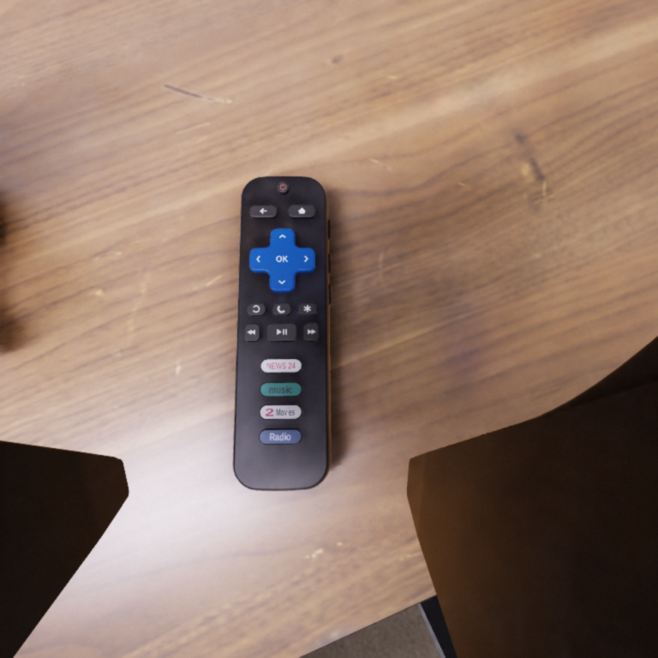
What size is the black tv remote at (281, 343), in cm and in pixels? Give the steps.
Real size ~ 13.8 cm
Edge pixels: (281, 490), (282, 176)
Size in pixels = sqrt((282 - 281)**2 + (490 - 176)**2) = 314 px
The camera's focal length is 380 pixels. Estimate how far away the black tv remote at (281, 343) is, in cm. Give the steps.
Depth = focal length * real size / size in pixels = 380 * 13.8 / 314 = 16.7 cm
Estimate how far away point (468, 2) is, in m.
0.222
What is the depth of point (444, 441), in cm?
18.0
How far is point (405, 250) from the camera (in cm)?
19.5
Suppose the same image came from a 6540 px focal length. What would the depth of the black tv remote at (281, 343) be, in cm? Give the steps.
Depth = focal length * real size / size in pixels = 6540 * 13.8 / 314 = 287.4 cm
